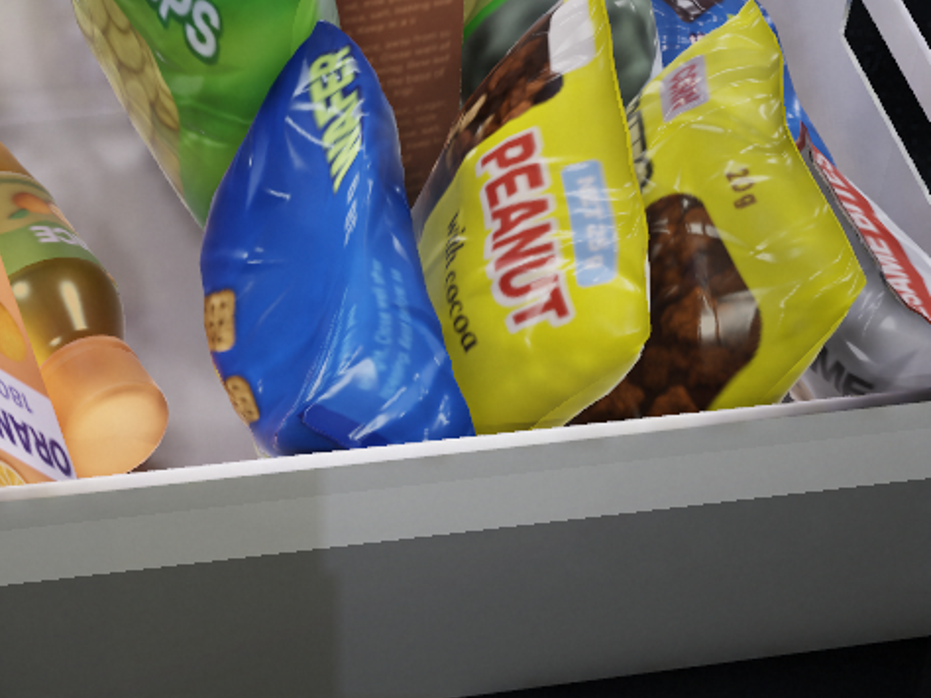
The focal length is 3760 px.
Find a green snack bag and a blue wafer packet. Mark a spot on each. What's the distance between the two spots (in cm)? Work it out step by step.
Green snack bag: at (152, 2), depth ≈ 91.3 cm
Blue wafer packet: at (283, 305), depth ≈ 86.3 cm
Offset across the image ≈ 7.7 cm
Depth offset = 91.3 - 86.3 = 5.0 cm
Distance = √(offset across the image² + depth offset²) = √(7.7² + 5.0²) = 9.2 cm
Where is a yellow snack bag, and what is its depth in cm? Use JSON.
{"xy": [543, 339], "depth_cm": 82.5}
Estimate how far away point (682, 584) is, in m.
0.86
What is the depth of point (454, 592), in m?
0.85
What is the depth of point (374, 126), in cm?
88.1
